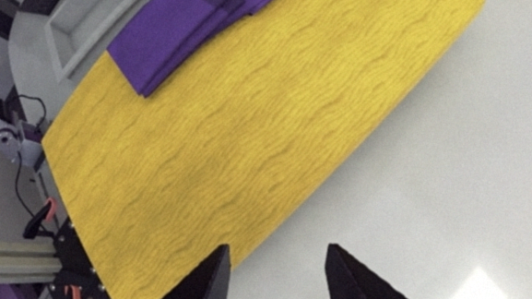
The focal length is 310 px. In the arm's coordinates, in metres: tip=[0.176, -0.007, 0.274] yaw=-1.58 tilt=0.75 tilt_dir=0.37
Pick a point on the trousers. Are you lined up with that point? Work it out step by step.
Trousers: at (183, 14)
Going straight down, the gripper lands at: (338, 243)
Gap right in the image ≈ -0.149 m
Gap up in the image ≈ 0.263 m
Image right, in the arm's axes = (cos(yaw), sin(yaw)) = (cos(-1.58), sin(-1.58)) = (-0.009, -1.000)
Image up, in the arm's axes = (-sin(yaw), cos(yaw)) = (1.000, -0.009)
Move = gap right × image right + gap up × image up = -0.149 × (-0.009, -1.000) + 0.263 × (1.000, -0.009) = (0.264, 0.147) m
Goal = tip + move = (0.176, -0.007) + (0.264, 0.147) = (0.440, 0.140) m
Length of the move = √(0.264² + 0.147²) = 0.302 m
Lined up (within 0.02 m)? 0.302 ≥ 0.02, so no
